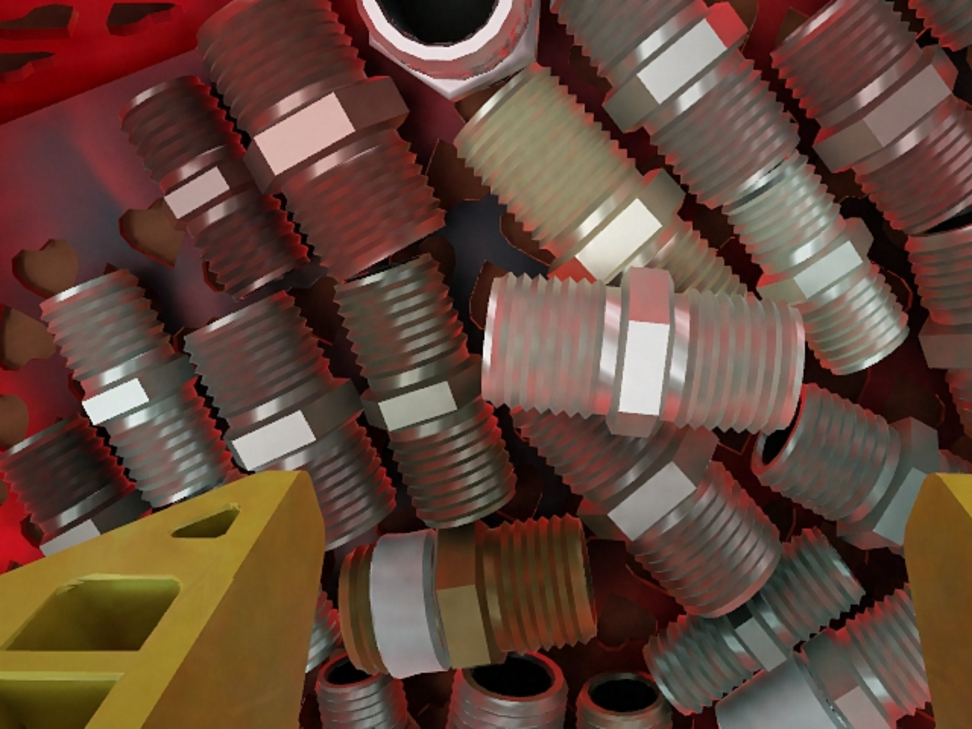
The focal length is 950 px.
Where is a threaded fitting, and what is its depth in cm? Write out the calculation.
Pixel: (438, 580)
Edges: (338, 613), (590, 577)
Span in pixels = √((590 − 338)² + (613 − 577)²) = 255 px
Real span ≈ 4.1 cm
Depth = focal length × real span / span in pixels = 950 × 4.1 / 255 = 15.3 cm
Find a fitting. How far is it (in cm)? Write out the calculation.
Pixel: (792, 609)
Edges: (660, 688), (842, 560)
Span in pixels = √((842 − 660)² + (688 − 560)²) = 223 px
Real span ≈ 3.8 cm
Depth = focal length × real span / span in pixels = 950 × 3.8 / 223 = 16.2 cm
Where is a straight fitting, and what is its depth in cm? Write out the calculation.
Pixel: (287, 381)
Edges: (240, 310), (349, 540)
Span in pixels = √((349 − 240)² + (540 − 310)²) = 255 px
Real span ≈ 4.0 cm
Depth = focal length × real span / span in pixels = 950 × 4.0 / 255 = 14.9 cm
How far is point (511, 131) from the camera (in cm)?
13.8
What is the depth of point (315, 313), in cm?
16.7
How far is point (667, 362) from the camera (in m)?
0.123
